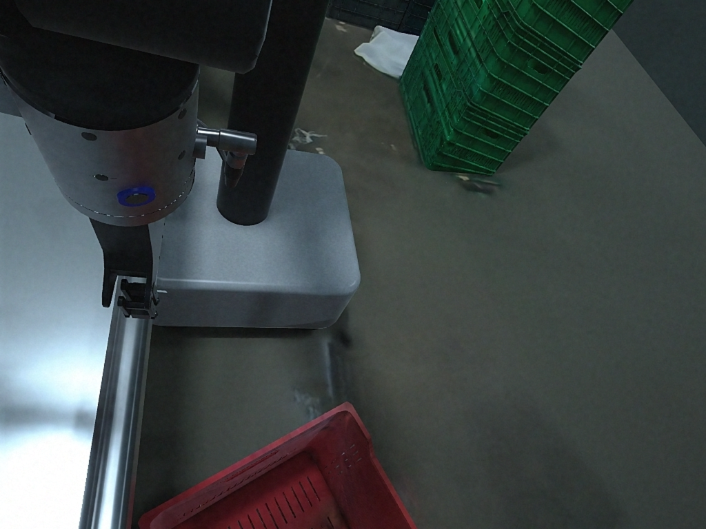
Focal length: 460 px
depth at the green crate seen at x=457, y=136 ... 1765 mm
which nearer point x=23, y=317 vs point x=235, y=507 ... point x=23, y=317
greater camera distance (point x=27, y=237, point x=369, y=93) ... point x=369, y=93
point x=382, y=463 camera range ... 1165 mm
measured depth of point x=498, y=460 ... 1275 mm
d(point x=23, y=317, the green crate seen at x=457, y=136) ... 1636 mm
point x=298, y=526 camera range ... 1021 mm
